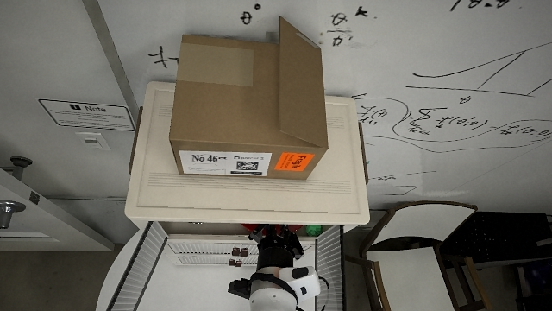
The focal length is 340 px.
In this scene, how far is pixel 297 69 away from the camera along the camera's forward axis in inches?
22.50

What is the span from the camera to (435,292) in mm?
1834

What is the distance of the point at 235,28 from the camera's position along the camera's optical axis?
0.621 metres

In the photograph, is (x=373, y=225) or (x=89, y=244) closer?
(x=89, y=244)

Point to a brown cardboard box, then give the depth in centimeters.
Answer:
[268,92], 58.8 centimeters

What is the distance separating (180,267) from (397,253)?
3.997 feet

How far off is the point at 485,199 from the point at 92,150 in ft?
5.508

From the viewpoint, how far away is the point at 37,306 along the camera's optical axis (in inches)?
72.99

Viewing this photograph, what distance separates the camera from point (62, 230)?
4.844 ft

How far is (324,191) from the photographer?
699mm

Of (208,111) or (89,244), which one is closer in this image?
(208,111)

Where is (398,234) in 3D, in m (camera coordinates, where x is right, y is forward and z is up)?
(0.645, 1.818, -0.417)

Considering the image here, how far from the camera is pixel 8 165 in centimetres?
122.0

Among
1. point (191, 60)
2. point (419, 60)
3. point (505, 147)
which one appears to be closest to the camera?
point (191, 60)

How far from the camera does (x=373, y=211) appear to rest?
185.6 cm

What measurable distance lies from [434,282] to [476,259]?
0.816 ft

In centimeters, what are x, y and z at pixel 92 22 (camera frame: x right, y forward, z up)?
(-31.9, 59.8, 23.2)

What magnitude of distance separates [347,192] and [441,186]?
0.921 metres
